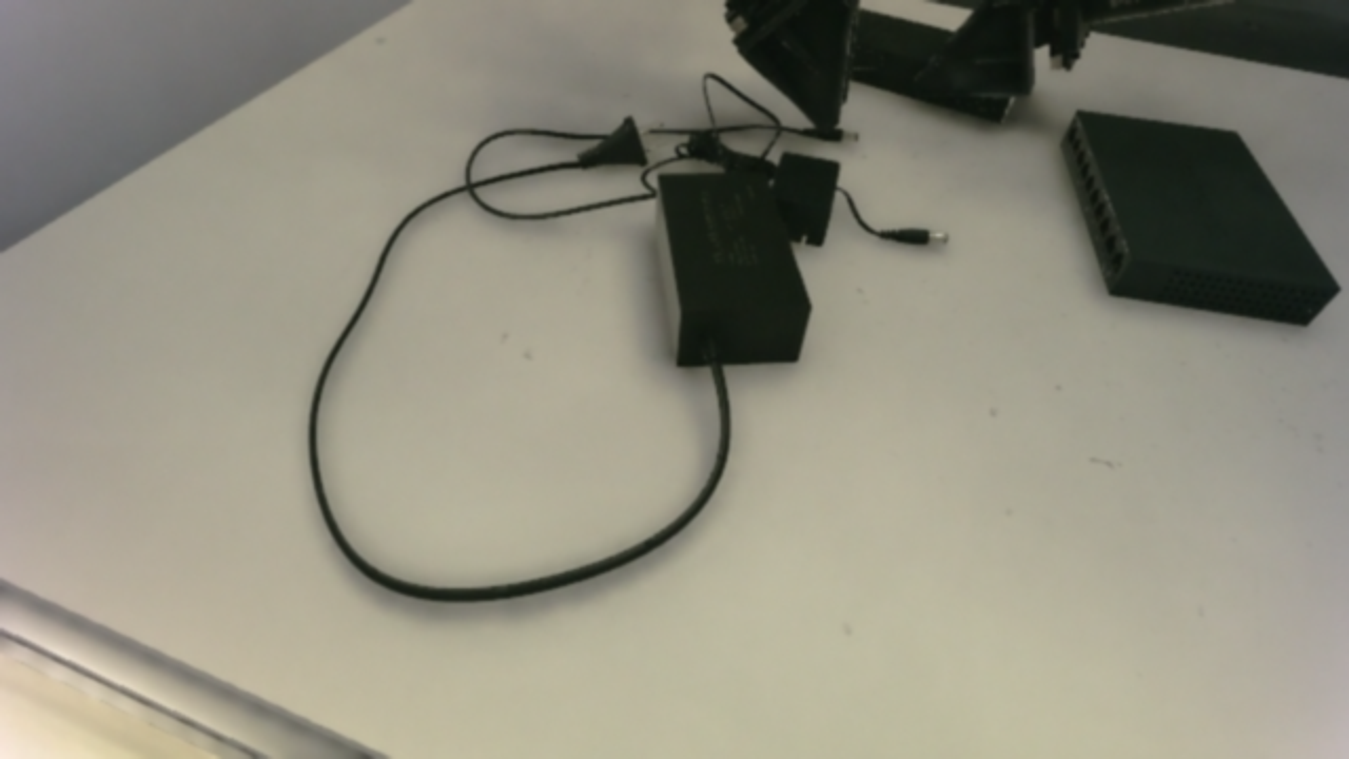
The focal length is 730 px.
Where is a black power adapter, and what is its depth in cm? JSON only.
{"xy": [709, 237], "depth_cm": 34.4}
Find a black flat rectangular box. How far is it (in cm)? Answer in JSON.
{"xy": [1175, 213], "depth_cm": 39.7}
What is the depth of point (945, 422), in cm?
32.2
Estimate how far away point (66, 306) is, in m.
0.342
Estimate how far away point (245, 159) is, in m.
0.432
